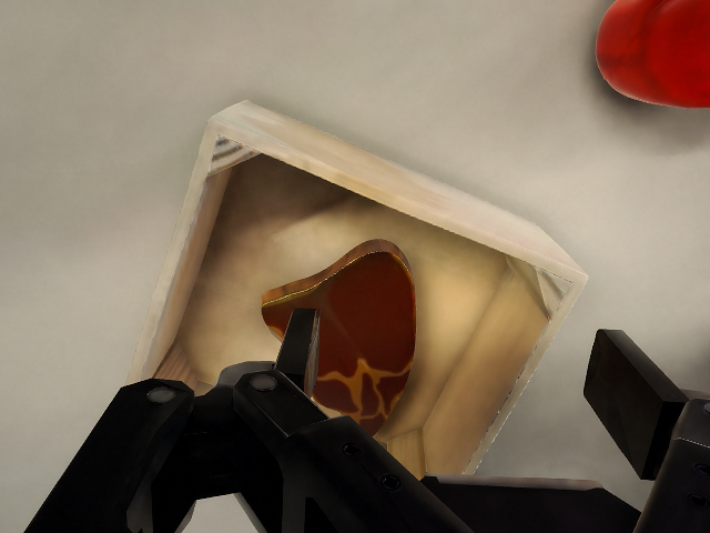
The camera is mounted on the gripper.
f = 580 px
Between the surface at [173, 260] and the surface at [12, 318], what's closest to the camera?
the surface at [173, 260]

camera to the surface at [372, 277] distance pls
approximately 24.1 cm

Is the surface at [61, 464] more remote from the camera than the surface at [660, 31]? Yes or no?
yes

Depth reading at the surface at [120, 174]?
approximately 24.6 cm

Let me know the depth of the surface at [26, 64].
approximately 23.1 cm

